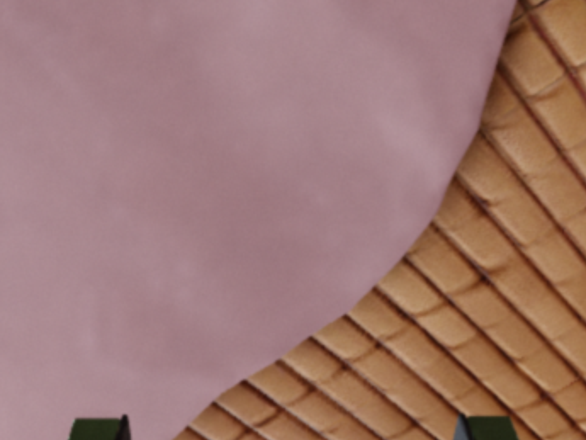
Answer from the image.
Estimate the distance from the camera to pixel column 439, row 102. A rough figure will do.
38cm

How far do you reckon pixel column 158, row 53 is from pixel column 343, row 51? A rough figure will do.
7cm

Camera distance of pixel column 362, row 398? A rough figure will do.
50cm

How far from the camera would you say pixel column 398, row 153 is? A rough figure will do.
39cm

What is the distance between the camera and pixel column 343, row 51? A rough figure will do.
36cm

